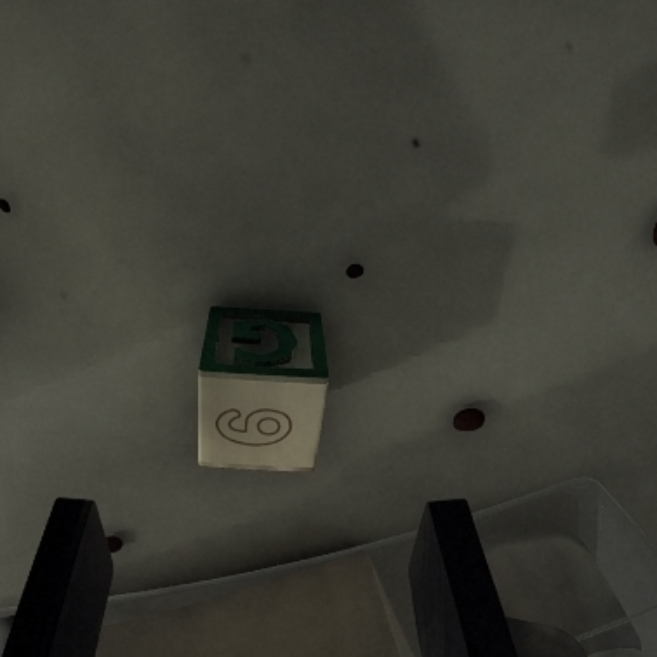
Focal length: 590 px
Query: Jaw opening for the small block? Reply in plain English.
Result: Best guess: 29mm.
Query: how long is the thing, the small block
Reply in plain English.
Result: Best guess, 41mm.
